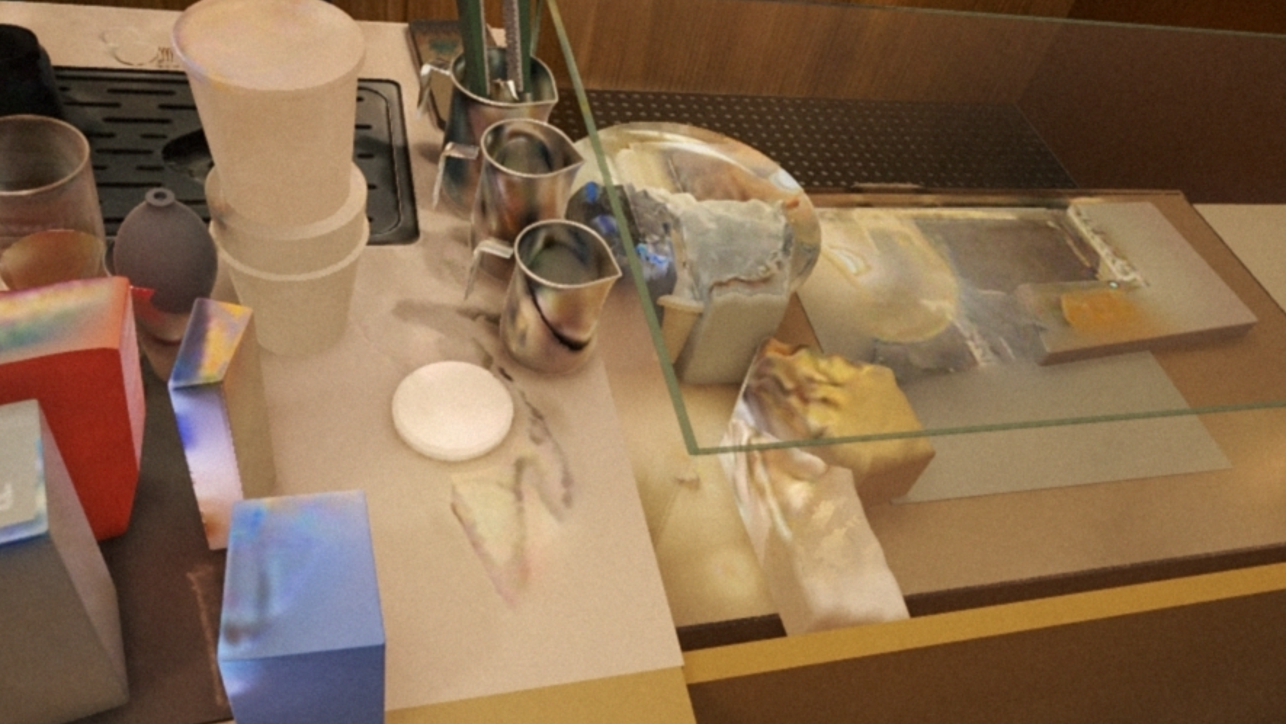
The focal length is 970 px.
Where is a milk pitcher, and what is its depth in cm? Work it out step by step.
Pixel: (571, 282)
Opposite edges: (511, 358), (564, 221)
Span in pixels = sqrt((564 - 511)**2 + (358 - 221)**2) = 147 px
Actual span ~ 9.4 cm
Distance = focal length * actual span / span in pixels = 970 * 9.4 / 147 = 62.0 cm
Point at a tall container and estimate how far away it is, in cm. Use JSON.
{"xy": [316, 221], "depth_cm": 52.6}
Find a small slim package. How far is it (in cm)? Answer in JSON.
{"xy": [217, 367], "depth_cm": 41.6}
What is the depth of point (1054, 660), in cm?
67.0
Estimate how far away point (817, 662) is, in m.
0.56
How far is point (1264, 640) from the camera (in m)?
0.77
